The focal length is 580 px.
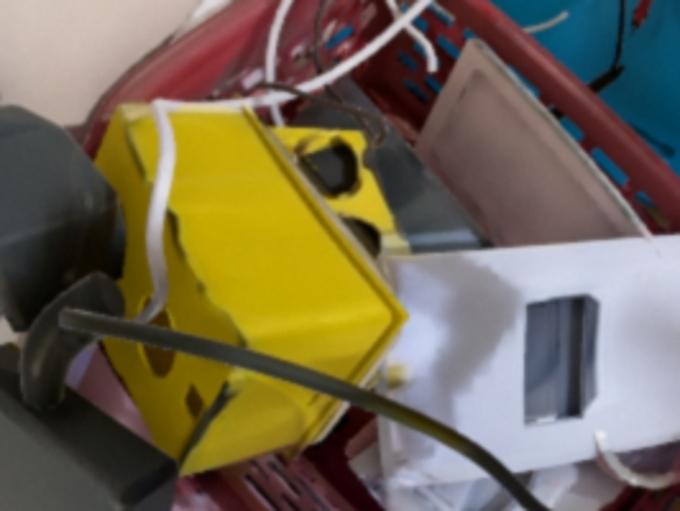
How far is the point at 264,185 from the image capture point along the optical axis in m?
0.17

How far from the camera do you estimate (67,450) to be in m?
0.12

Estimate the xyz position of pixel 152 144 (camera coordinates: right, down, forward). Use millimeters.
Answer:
(-53, -31, 156)

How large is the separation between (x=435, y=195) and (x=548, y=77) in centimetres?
6.2

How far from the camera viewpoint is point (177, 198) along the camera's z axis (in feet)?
0.47

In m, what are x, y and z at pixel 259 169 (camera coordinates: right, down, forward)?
(-0.024, -0.025, 0.171)

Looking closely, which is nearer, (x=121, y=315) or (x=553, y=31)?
(x=121, y=315)

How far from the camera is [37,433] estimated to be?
0.12 m

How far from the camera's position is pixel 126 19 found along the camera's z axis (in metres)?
0.20

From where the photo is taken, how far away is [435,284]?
0.18 m

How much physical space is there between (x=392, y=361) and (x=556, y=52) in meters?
0.21

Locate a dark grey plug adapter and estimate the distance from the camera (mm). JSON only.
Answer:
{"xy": [3, 172], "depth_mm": 123}

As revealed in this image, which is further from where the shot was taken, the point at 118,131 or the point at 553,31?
the point at 553,31

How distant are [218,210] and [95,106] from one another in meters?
0.10

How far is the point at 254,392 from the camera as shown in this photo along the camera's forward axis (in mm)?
135

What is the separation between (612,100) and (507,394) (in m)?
0.19

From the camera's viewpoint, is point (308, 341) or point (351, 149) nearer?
point (308, 341)

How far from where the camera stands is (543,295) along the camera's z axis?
0.18 meters
